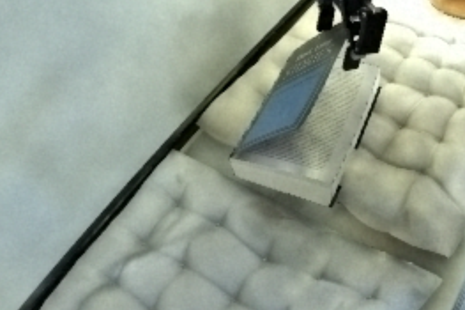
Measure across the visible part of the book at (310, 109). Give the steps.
Real span ≈ 14.6 cm
Endpoints: (268, 91), (363, 132)
Apparent span = √((363 − 268)² + (132 − 91)²) = 103 px
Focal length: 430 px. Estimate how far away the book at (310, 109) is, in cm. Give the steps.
Depth = focal length × real span / apparent span = 430 × 14.6 / 103 = 61.0 cm
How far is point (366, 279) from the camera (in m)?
0.453
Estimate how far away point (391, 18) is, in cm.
74.9
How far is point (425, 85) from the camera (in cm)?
63.1
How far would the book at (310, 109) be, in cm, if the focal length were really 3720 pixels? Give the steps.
Depth = focal length × real span / apparent span = 3720 × 14.6 / 103 = 527.3 cm
